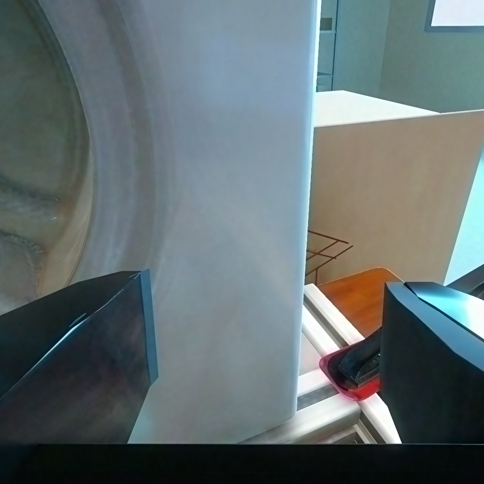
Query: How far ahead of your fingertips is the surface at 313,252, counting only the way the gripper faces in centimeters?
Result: 33.6 cm.
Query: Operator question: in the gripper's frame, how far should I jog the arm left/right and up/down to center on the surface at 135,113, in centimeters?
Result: Left by 4.5 cm, up by 4.7 cm.
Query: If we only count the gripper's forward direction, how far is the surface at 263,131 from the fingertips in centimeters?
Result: 5.8 cm.
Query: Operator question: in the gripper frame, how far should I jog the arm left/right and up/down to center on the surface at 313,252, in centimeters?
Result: Right by 4.6 cm, down by 9.0 cm.
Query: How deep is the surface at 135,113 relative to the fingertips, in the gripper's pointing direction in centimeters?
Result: 5.9 cm.
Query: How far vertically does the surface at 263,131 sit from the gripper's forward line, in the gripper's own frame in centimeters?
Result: Up by 4.1 cm.
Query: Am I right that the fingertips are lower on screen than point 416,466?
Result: No.
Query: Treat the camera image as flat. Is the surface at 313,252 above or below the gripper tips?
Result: Above.
